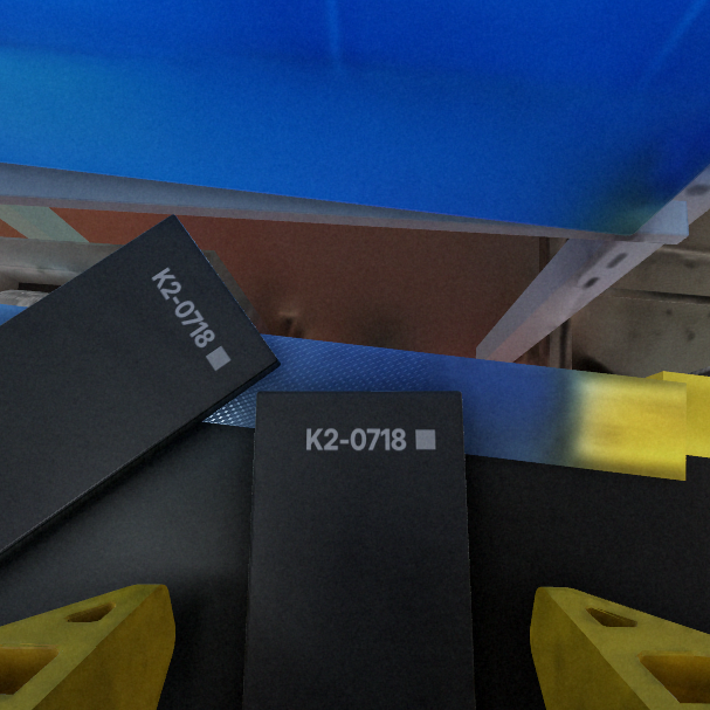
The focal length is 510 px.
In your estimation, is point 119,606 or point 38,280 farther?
point 38,280

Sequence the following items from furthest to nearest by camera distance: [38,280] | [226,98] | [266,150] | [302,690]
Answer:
[38,280] > [266,150] > [226,98] > [302,690]

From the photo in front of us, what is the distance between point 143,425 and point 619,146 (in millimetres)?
254

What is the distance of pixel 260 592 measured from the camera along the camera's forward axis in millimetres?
101

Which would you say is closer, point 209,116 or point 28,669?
point 28,669

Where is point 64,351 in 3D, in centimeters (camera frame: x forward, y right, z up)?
(11.3, -6.5, 0.1)

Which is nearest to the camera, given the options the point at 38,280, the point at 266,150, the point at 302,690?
the point at 302,690

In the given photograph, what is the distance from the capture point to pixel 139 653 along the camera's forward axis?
0.260ft

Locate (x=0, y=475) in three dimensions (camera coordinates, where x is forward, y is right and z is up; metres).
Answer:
(0.107, -0.075, -0.026)

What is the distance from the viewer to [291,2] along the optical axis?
7.89 inches

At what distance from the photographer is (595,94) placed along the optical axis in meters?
0.223

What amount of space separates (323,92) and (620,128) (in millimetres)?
140

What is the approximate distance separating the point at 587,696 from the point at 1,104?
371 millimetres

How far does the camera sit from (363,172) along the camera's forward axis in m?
0.304

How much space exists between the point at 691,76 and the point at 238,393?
22.1cm

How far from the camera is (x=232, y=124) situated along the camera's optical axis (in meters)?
0.278

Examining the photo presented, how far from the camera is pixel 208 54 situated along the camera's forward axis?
23.2 centimetres

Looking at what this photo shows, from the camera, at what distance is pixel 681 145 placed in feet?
0.805

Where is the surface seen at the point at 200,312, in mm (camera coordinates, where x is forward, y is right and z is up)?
(115, -35, 9)

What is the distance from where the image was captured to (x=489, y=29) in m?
0.200

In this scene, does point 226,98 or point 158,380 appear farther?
point 226,98

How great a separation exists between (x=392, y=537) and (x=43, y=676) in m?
0.062

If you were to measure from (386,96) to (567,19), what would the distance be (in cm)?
8.1
